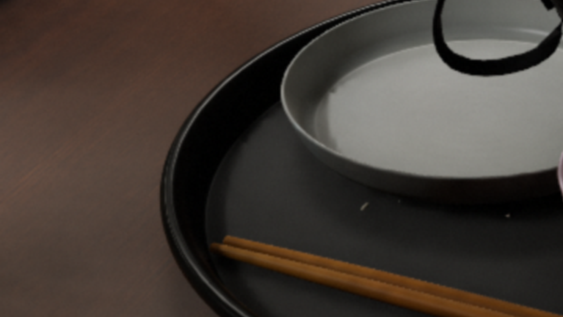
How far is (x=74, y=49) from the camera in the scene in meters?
0.82

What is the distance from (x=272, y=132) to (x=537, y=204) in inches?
5.62

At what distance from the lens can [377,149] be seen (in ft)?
2.23

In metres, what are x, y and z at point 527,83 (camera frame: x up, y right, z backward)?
(0.037, 0.122, -0.720)

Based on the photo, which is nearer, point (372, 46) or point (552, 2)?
point (552, 2)

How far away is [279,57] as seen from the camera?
739mm

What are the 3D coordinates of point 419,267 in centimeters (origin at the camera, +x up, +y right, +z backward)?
(-4.5, 5.7, -59.9)

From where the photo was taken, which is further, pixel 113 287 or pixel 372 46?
pixel 372 46

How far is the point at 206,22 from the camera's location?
0.83 m

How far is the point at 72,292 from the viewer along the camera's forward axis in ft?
2.02

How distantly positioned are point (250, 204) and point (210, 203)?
0.02 m

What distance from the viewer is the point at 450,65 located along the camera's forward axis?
46.0cm

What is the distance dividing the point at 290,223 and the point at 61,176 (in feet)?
0.42

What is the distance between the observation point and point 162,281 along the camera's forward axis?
61.7 centimetres

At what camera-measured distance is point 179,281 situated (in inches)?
24.26

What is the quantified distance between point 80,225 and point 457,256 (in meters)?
0.17
